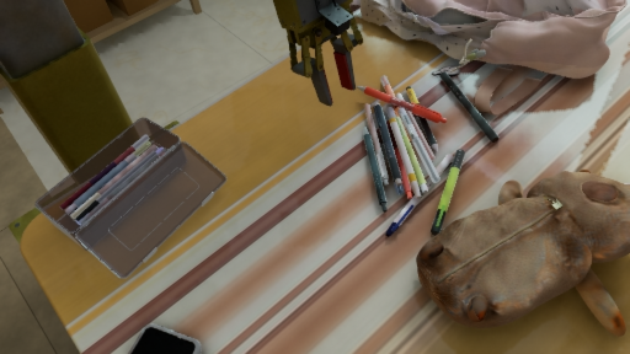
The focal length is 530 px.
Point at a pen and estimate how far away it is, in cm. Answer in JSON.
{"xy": [145, 145], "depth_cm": 75.1}
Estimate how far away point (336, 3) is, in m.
0.657
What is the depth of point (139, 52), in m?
2.195
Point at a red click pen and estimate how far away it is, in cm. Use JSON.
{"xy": [438, 117], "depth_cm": 73.2}
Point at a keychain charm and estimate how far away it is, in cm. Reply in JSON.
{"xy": [471, 55], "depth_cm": 77.1}
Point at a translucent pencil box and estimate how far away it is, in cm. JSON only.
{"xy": [187, 182], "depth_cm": 69.7}
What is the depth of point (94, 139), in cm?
96.2
